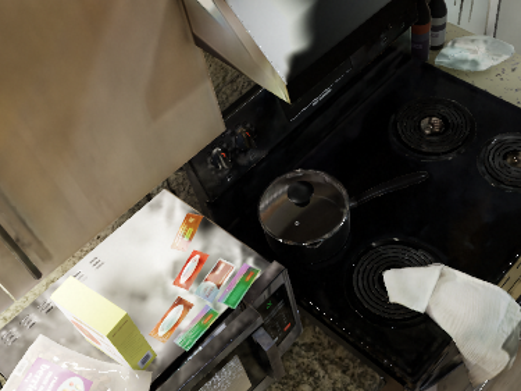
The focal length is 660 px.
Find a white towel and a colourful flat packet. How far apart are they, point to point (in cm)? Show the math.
White towel: at (443, 288), depth ≈ 140.0 cm
Colourful flat packet: at (204, 322), depth ≈ 117.8 cm
Gap in the image plane ≈ 47.1 cm
Depth gap = 140.0 - 117.8 = 22.2 cm
Total distance = √(gap in the image plane² + depth gap²) = √(47.1² + 22.2²) = 52.1 cm
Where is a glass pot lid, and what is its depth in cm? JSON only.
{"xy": [309, 202], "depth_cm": 145.2}
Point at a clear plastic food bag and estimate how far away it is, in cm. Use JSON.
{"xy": [89, 390], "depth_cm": 108.6}
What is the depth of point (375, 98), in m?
1.778
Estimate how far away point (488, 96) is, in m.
1.733
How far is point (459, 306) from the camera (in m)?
1.374
